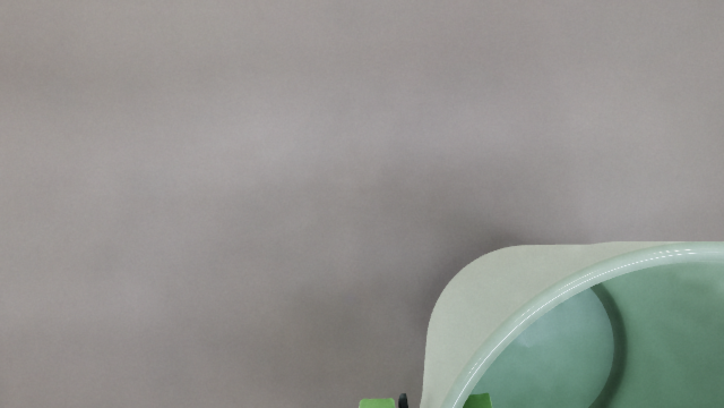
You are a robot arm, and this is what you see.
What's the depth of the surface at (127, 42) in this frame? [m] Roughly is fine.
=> I'd estimate 0.30 meters.
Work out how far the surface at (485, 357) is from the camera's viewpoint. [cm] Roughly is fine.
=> 13 centimeters or so.
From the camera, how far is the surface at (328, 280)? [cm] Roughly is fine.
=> 31 centimeters, roughly.
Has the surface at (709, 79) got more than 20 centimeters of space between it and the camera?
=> yes
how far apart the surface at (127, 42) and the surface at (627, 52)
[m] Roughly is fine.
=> Best guess: 0.18 meters.
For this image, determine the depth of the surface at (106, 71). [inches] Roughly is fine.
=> The camera is 12 inches from the surface at (106, 71).
